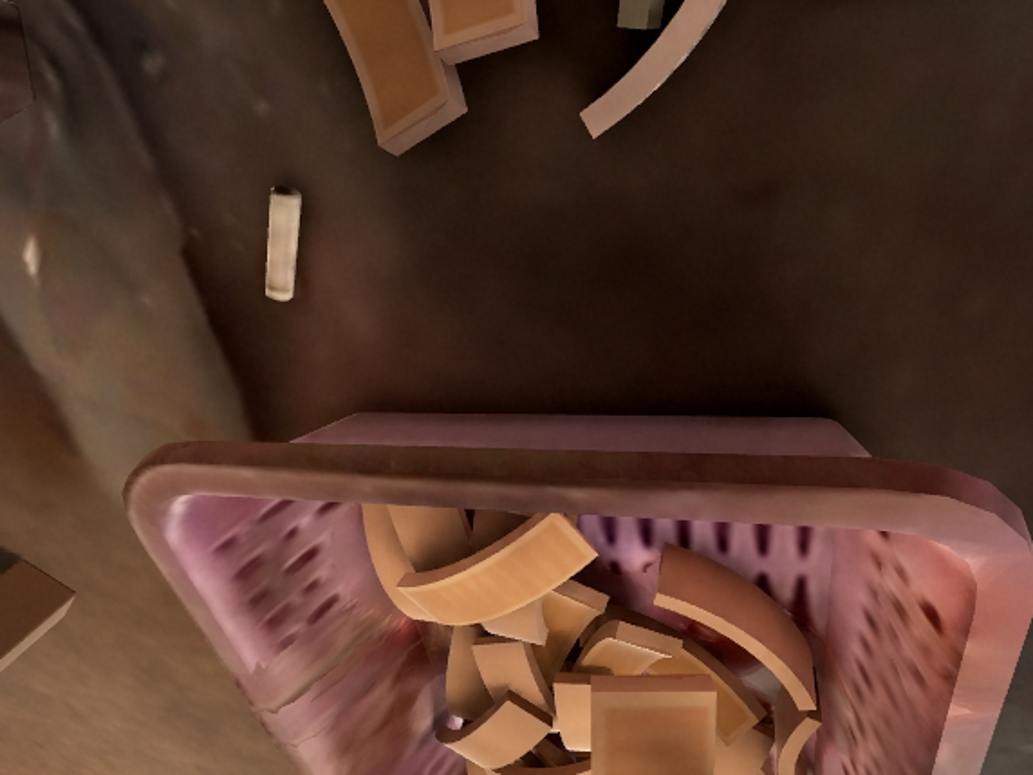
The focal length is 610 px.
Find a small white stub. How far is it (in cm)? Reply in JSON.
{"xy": [279, 217], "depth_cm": 16.4}
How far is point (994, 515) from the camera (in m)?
0.104
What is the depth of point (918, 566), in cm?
13.2
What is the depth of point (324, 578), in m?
0.204
